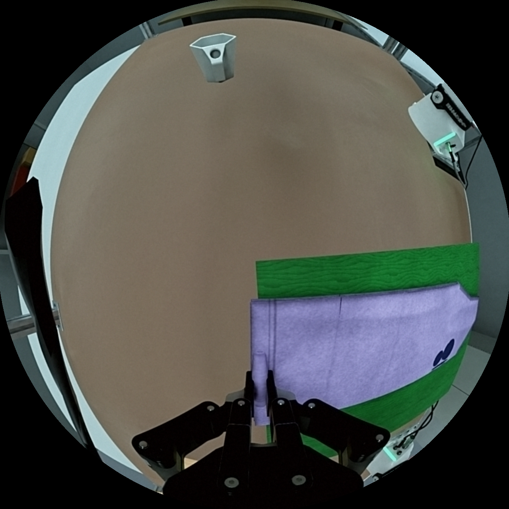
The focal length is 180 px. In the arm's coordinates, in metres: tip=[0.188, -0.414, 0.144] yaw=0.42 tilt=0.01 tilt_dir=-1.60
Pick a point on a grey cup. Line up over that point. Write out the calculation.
Grey cup: at (213, 65)
Spot straight below the gripper: (257, 328)
Gap right in the picture: about -0.077 m
Gap up in the picture: about 0.431 m
Picture right, in the arm's axes = (cos(yaw), sin(yaw)) = (cos(0.42), sin(0.42)) = (0.913, 0.408)
Picture up, in the arm's axes = (-sin(yaw), cos(yaw)) = (-0.408, 0.913)
Move = gap right * picture right + gap up * picture up = -0.077 * (0.913, 0.408) + 0.431 * (-0.408, 0.913) = (-0.246, 0.362) m
New position = tip + move = (0.188, -0.414) + (-0.246, 0.362) = (-0.058, -0.052) m
Length of the move = sqrt((-0.246)^2 + 0.362^2) = 0.438 m
Lined up before moving (within 0.02 m)? 0.438 >= 0.02, so no
